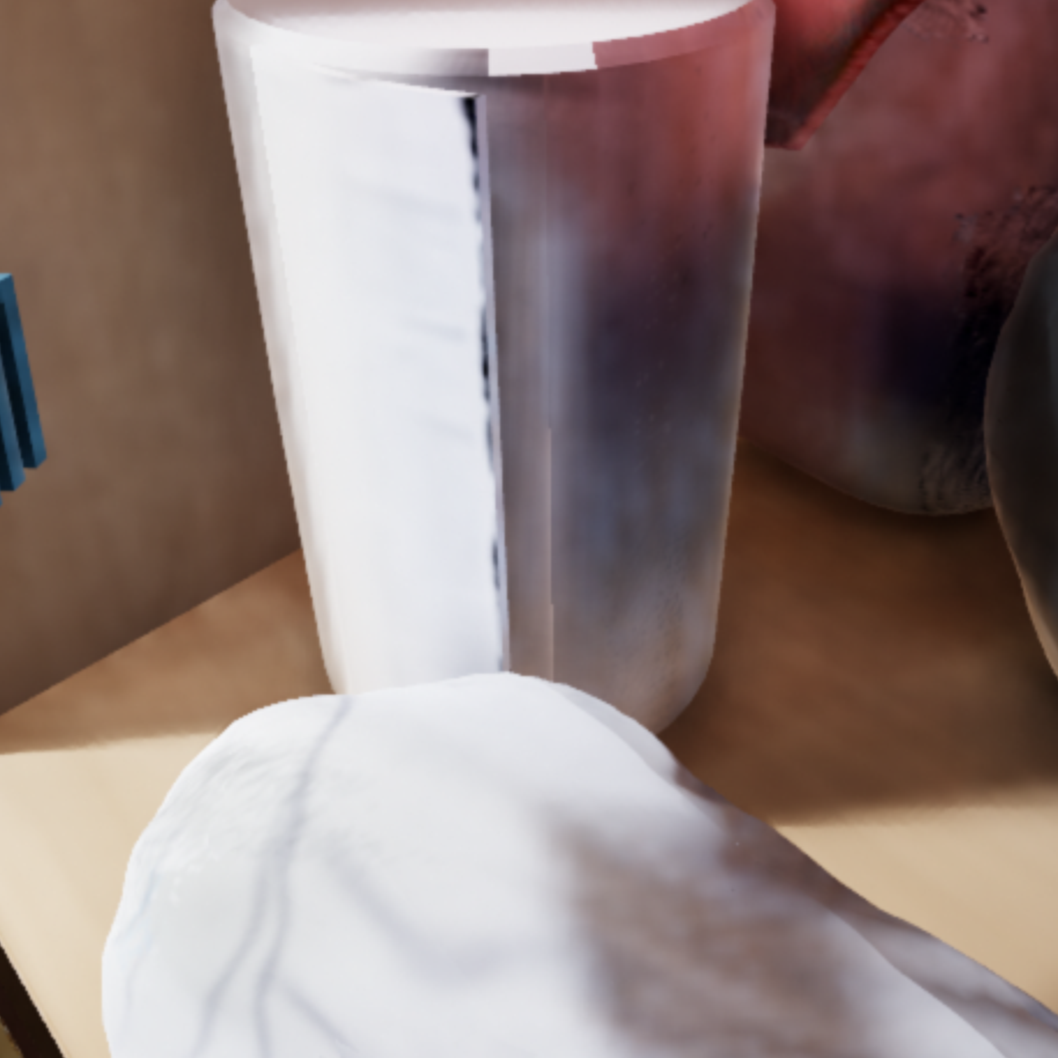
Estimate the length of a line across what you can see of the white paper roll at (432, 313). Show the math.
True span ≈ 7.3 cm
Edge pixels: (259, 299), (745, 341)
Apparent span = √((745 - 259)² + (341 - 299)²) = 488 px
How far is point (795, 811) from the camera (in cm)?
18.8
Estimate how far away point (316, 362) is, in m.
0.150
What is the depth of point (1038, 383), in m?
0.170
